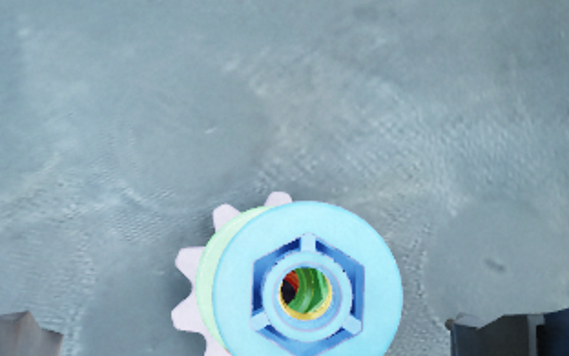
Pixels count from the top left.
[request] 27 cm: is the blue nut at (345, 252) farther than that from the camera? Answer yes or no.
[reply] No.
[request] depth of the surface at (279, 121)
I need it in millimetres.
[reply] 219 mm.
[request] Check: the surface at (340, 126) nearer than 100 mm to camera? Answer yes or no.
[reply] No.
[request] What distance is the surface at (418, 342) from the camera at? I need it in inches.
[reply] 8.5 in.
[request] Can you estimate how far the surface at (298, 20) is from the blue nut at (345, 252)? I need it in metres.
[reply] 0.097 m.
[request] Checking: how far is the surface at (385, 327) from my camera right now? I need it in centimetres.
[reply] 14.2 cm.
